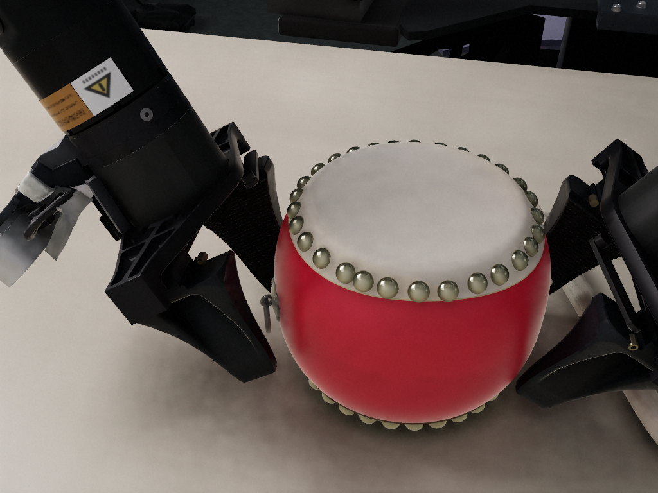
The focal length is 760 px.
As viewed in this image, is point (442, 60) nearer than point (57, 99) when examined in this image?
No

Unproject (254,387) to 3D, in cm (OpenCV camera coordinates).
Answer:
(-4.0, 7.6, 40.8)

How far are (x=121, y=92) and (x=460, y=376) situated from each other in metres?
0.196

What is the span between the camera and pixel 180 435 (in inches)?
15.10

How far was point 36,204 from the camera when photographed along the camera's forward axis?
1.262 ft

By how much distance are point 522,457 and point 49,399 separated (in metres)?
0.246

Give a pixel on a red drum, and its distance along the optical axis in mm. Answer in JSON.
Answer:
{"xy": [424, 253], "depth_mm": 328}

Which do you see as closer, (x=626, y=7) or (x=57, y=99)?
(x=57, y=99)

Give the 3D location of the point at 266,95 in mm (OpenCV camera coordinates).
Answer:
(-54, -133, 665)

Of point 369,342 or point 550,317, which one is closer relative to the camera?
point 369,342

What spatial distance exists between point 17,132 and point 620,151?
1.511 ft

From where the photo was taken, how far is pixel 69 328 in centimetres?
44.2

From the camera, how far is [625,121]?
2.070 ft

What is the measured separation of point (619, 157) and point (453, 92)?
28.5 cm

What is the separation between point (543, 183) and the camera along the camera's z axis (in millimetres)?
559

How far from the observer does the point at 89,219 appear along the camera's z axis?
524 millimetres

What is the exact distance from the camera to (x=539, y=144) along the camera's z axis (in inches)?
23.73

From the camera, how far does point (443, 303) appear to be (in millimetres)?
323
